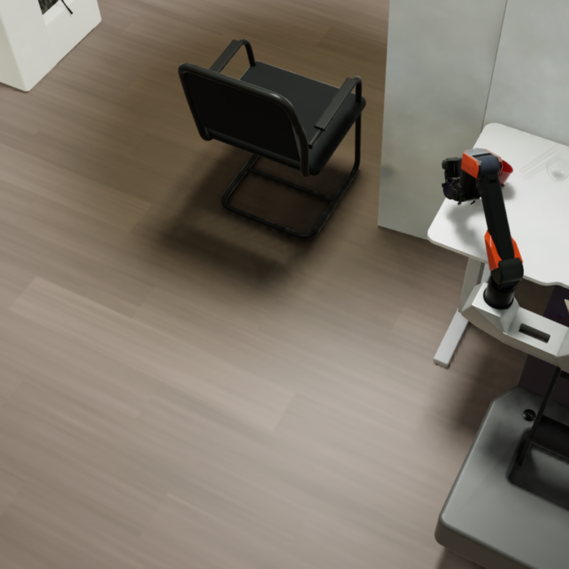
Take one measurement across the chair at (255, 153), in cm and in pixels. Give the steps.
Real span ≈ 65.0 cm
Opposite edges: (236, 214), (284, 69)
Span in pixels = √((284 − 236)² + (214 − 69)²) = 153 px
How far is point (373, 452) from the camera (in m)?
3.192
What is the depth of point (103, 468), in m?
3.156
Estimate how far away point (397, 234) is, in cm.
380.7
